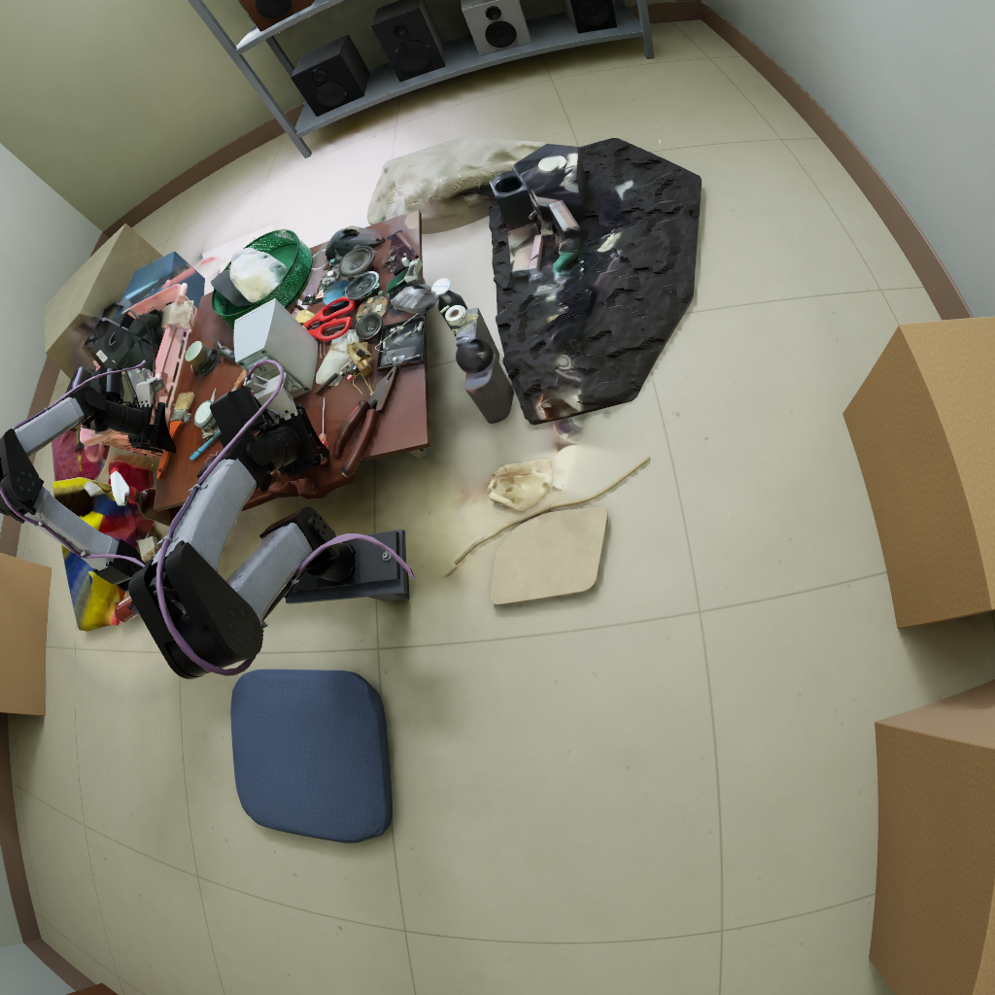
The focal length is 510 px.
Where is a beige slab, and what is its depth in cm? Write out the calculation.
Pixel: (553, 540)
Edge pixels: (493, 563), (603, 547)
Size in pixels = √((603 − 493)² + (563 − 547)²) = 111 px
True size ≈ 19.7 cm
Depth = focal length × true size ÷ size in pixels = 510 × 19.7 ÷ 111 = 90.5 cm
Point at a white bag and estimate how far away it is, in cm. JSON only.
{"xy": [252, 271], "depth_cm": 97.2}
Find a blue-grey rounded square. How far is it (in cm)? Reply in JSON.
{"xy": [305, 786], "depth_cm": 85.1}
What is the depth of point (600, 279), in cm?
101.4
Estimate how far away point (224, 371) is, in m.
1.045
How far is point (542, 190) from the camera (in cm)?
99.9
